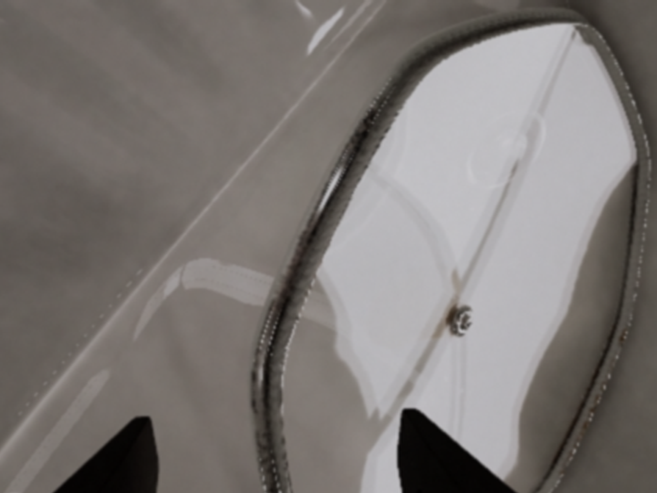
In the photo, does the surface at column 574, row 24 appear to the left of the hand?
no
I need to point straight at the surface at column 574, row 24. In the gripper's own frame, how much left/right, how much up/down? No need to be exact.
right by 0.13m / up by 0.06m
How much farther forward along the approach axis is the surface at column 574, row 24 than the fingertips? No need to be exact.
0.18m
